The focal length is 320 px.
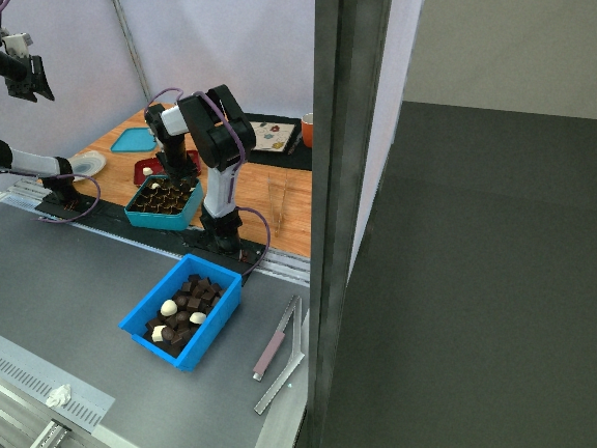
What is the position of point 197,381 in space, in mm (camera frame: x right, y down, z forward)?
(-201, 308, 614)

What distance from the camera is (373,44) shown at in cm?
14.9

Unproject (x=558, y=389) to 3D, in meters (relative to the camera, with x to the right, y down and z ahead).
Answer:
(0.997, 0.641, 1.354)

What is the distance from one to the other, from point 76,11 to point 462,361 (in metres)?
2.102

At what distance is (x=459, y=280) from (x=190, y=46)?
170.1 cm

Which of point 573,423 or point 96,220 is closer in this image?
point 96,220

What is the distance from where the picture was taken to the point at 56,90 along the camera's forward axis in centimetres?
116.8

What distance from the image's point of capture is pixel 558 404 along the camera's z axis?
1.314 meters

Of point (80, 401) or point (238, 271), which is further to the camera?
point (238, 271)

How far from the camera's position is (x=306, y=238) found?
0.894 meters

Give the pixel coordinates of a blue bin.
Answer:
(185,363)

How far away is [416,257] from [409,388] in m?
0.704

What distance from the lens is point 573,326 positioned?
5.074ft

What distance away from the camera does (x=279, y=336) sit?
0.667m

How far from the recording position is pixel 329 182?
220 millimetres

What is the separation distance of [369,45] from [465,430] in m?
1.490

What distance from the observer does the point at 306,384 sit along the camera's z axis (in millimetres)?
616

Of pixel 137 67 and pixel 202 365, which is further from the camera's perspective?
pixel 137 67

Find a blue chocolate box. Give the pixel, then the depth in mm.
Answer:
(191,204), 935 mm
